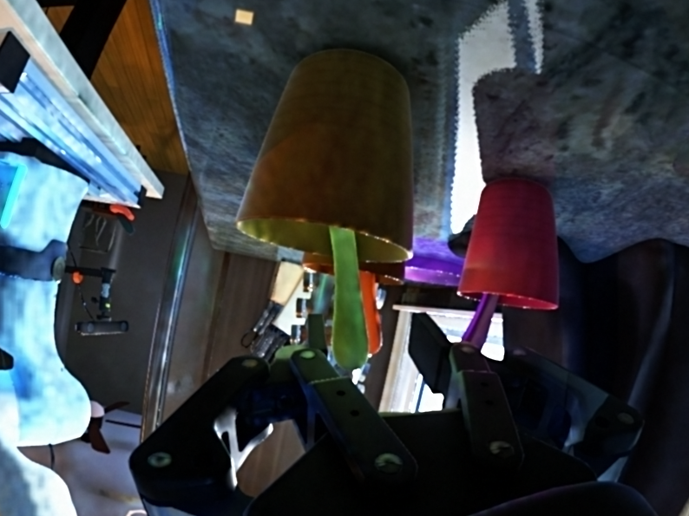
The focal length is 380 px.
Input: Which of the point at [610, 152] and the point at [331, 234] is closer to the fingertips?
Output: Relative to the fingertips, the closer of the point at [331, 234] and the point at [610, 152] is the point at [331, 234].
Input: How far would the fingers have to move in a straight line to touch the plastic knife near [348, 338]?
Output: The gap between the jaw tips and the plastic knife near [348, 338] is about 1.7in.
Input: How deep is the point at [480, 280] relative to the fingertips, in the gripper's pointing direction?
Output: The along-axis distance from the fingertips to the point at [480, 280] works out to 2.5in.
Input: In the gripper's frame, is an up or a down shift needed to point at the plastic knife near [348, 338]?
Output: In the end effector's frame, pointing straight at the plastic knife near [348, 338] requires the gripper to move down.
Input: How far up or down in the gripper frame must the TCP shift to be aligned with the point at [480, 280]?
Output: From the hand camera's perspective, the point at [480, 280] is offset from the gripper centerline by 0.2in up.
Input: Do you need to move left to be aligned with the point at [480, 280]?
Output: no
